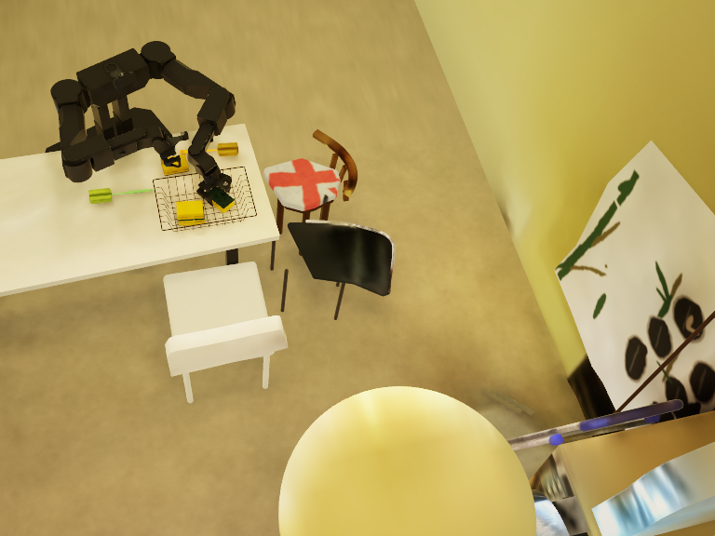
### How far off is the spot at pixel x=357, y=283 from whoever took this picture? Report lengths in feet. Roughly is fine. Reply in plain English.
I'd estimate 12 feet.

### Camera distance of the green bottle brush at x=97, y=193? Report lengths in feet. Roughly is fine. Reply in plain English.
Somewhere near 10 feet.

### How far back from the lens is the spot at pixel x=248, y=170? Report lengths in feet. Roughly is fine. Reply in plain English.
It's about 11 feet away.

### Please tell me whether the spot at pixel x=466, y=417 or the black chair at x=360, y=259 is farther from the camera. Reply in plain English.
The black chair at x=360, y=259 is the more distant one.

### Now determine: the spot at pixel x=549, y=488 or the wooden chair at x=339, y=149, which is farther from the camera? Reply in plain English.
The wooden chair at x=339, y=149 lies farther out.

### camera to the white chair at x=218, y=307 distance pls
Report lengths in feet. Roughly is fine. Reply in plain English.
11 feet.

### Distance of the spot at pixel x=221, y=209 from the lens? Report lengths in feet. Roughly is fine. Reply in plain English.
Its depth is about 11 feet.

